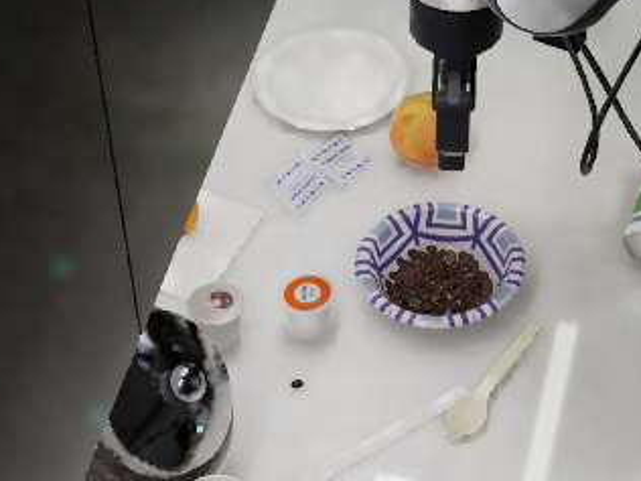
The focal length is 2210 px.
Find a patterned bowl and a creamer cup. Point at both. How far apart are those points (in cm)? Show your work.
Patterned bowl: pixel (463, 246), depth ≈ 202.1 cm
Creamer cup: pixel (216, 301), depth ≈ 191.1 cm
Offset in the image plane ≈ 21.3 cm
Depth offset = 202.1 - 191.1 = 11.0 cm
Distance = √(offset in the image plane² + depth offset²) = √(21.3² + 11.0²) = 24.0 cm
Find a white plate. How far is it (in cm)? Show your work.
Position in the image: (321, 78)
Edges: (254, 79), (409, 79)
Span in pixels = 409 - 254 = 155 px
Physical span ≈ 15.2 cm
Depth = focal length × physical span / span in pixels = 2210 × 15.2 / 155 = 216.7 cm
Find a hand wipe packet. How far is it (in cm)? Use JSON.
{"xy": [299, 183], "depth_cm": 207.9}
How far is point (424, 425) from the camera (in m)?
1.877
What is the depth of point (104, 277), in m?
1.078
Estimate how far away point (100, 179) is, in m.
1.051
